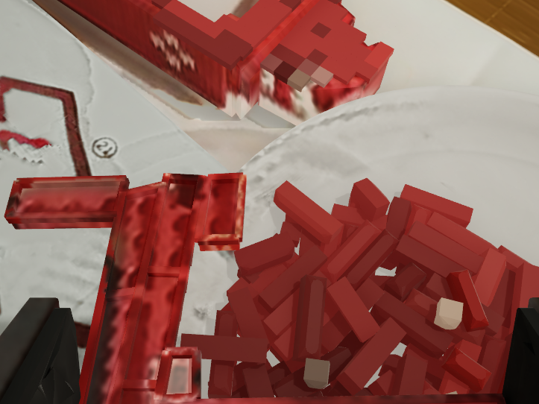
Which do the jaws come closer to, the small beige block at [452, 308] or the red rectangular frame assembly at [290, 55]? The small beige block
how much to nudge the hand left or right for the small red block at [464, 370]
Measure in cm. Right: 4cm
Is the gripper going to be short of the small red block at [464, 370] even after moving 13cm in the direction it points? (yes/no) No
